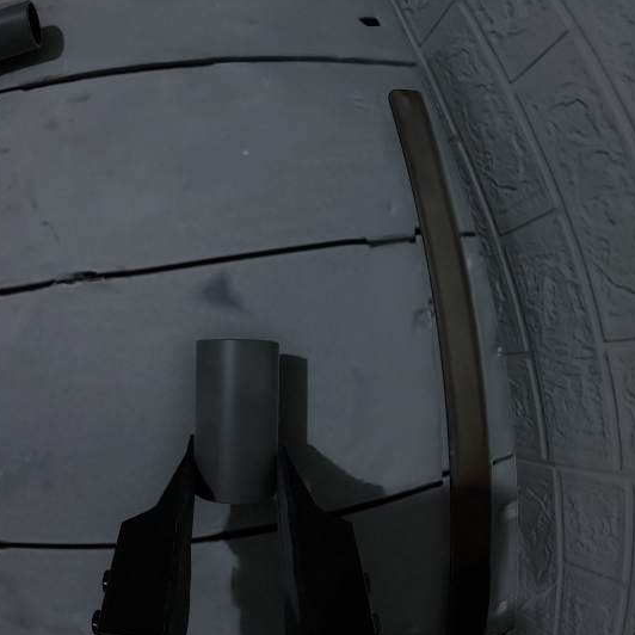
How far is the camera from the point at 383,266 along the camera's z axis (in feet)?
0.488

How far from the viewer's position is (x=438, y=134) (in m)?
0.161

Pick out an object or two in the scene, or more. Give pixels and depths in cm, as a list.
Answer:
- long flat blade (464, 427): 14.8 cm

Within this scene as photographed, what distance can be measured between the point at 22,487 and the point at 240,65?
0.171 metres

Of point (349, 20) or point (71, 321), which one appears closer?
point (71, 321)

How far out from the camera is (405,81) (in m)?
0.163

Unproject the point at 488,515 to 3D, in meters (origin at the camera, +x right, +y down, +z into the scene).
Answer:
(0.068, 0.075, 0.148)

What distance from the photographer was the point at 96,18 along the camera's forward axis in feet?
0.432

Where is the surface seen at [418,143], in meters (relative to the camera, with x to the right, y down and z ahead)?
(0.041, -0.066, 0.157)

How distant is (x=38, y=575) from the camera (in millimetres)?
106

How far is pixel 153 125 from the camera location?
0.133 meters

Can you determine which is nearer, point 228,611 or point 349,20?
point 228,611

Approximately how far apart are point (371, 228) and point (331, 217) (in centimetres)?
1.5

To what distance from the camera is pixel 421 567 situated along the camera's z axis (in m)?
0.141

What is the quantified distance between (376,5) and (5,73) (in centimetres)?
16.7

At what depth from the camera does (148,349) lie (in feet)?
0.411

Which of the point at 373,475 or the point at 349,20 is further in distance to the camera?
the point at 349,20

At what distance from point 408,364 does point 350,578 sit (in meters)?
0.088
